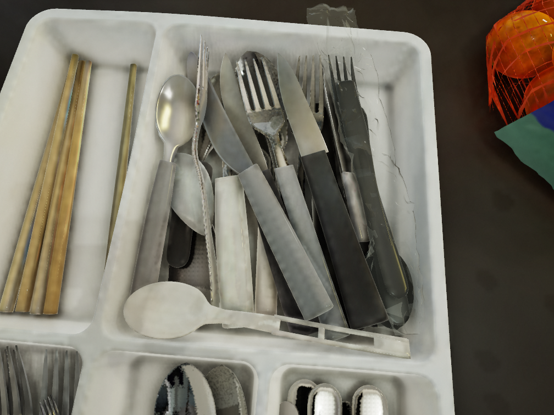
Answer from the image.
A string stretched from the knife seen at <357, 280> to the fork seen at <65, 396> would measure 19cm.
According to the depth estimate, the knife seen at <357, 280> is 21cm from the camera.
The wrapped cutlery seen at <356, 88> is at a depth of 24cm.
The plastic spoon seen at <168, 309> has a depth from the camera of 21cm.
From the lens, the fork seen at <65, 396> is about 21cm away.
